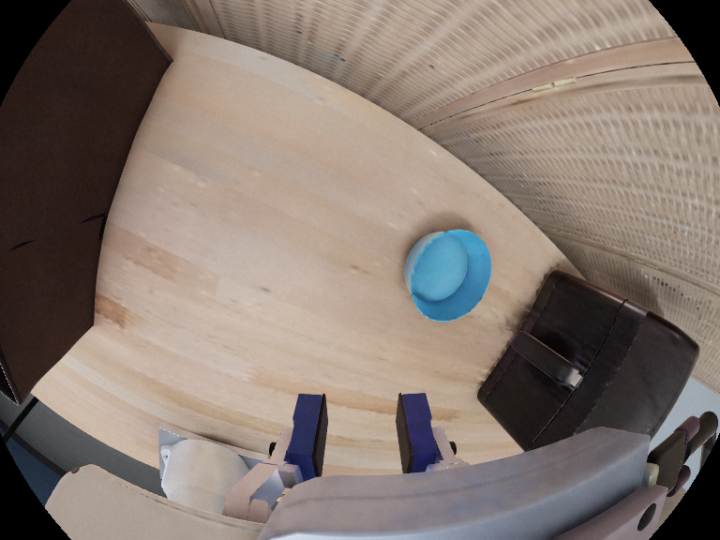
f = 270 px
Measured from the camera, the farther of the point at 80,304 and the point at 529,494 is the point at 80,304.
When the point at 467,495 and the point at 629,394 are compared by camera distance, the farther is the point at 629,394.
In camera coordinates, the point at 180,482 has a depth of twenty-six centimetres.
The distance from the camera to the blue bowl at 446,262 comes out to thirty-six centimetres.
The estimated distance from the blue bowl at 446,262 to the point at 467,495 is thirty-four centimetres.
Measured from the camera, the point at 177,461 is twenty-nine centimetres away.
